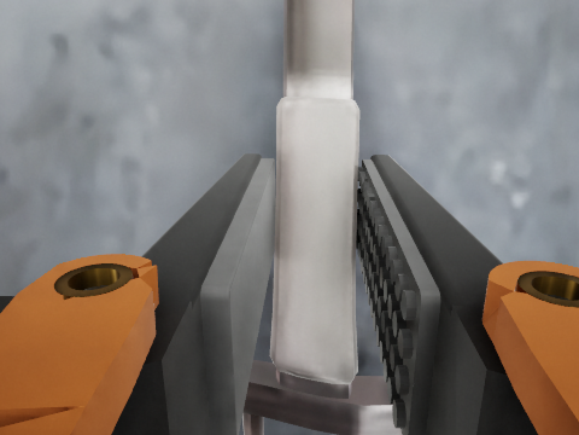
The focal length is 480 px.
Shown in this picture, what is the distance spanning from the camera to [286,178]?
0.339 ft

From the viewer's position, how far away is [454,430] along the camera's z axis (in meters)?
0.043

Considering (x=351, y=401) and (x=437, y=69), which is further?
(x=437, y=69)

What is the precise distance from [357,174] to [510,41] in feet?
0.195

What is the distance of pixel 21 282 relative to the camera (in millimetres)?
134

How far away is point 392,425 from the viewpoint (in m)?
0.101

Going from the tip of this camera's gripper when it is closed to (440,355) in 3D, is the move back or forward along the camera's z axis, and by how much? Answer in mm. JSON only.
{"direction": "back", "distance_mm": 61}

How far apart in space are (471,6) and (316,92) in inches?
2.13

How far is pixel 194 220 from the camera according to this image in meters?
0.066

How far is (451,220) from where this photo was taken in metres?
0.066

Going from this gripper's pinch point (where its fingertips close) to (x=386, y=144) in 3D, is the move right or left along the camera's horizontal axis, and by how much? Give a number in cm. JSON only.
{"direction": "right", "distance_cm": 2.0}

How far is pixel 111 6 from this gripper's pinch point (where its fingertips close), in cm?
7.9

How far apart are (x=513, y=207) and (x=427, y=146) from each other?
0.091 feet

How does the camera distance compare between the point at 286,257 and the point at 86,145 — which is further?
the point at 86,145

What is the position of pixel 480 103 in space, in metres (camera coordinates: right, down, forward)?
(0.050, -0.030, 0.126)

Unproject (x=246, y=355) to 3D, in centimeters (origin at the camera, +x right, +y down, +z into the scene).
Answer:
(-0.6, 1.8, 6.3)

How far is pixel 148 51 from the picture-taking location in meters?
0.129

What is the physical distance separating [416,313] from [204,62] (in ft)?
0.331

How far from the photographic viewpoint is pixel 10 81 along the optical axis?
0.132 m

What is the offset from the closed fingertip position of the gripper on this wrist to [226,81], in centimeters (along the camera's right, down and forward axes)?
(-2.3, -3.3, 2.0)

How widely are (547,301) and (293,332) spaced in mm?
72

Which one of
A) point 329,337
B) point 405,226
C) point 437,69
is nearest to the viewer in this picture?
point 405,226

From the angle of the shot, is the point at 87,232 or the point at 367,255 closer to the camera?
the point at 367,255

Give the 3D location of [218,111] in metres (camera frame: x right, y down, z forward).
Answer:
(-0.019, -0.028, 0.129)

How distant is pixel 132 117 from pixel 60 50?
0.087ft

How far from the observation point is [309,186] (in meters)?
0.102

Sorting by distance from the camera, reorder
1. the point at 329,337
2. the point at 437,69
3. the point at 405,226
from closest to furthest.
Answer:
the point at 405,226 → the point at 329,337 → the point at 437,69
